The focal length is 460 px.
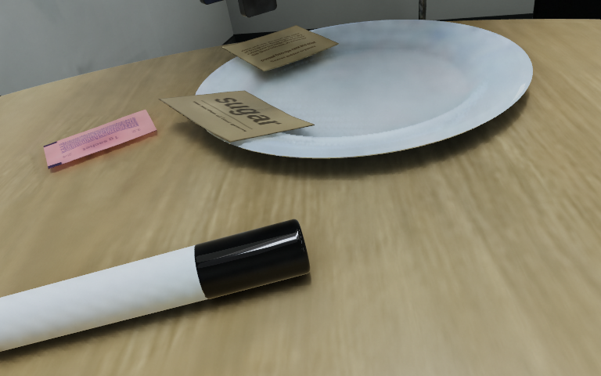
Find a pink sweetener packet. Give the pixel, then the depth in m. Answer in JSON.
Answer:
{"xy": [120, 134], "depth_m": 0.267}

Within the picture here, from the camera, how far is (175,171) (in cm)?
23.0

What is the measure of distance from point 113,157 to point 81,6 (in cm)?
157.6

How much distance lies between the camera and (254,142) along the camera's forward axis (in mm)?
216

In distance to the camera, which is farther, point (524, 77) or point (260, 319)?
point (524, 77)

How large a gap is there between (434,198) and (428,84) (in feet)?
0.345

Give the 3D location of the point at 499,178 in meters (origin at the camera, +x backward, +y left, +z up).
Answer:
(-0.187, -0.080, 0.004)

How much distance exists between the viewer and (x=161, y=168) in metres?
0.235

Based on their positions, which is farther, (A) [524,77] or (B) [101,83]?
(B) [101,83]

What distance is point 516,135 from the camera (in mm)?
210

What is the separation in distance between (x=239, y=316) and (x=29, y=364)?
2.64 inches

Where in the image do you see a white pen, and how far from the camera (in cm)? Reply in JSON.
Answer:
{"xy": [167, 291], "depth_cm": 14.4}

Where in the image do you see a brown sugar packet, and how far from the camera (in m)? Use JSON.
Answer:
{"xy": [222, 116], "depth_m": 0.241}

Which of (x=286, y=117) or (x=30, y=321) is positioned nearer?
(x=30, y=321)

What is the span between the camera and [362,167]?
0.208 meters

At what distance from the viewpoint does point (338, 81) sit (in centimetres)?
28.7

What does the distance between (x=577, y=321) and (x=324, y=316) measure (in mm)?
71

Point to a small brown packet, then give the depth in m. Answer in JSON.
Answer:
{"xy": [303, 45], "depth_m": 0.321}

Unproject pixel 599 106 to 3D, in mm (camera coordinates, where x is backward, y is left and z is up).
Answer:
(-220, -142, 39)

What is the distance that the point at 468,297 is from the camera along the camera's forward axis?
0.141 meters

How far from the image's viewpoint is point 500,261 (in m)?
0.151
